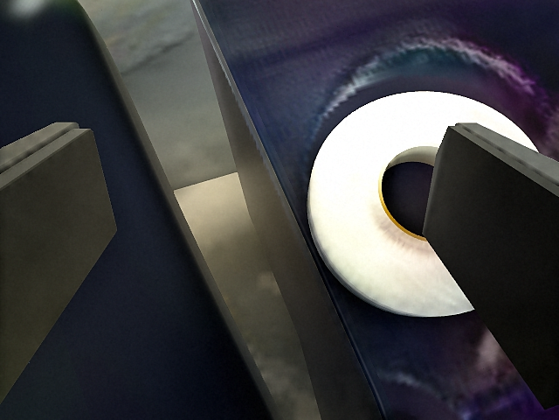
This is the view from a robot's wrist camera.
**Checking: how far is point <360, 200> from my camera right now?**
approx. 13.8cm

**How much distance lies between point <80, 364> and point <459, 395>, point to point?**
approx. 12.8cm

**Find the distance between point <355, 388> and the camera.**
approx. 20.0cm

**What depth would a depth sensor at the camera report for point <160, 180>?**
approx. 12.3cm

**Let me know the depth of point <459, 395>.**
approx. 13.2cm

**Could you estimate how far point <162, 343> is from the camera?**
approx. 9.8cm

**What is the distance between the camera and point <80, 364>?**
approx. 9.7cm

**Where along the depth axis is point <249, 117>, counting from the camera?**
approx. 17.3cm

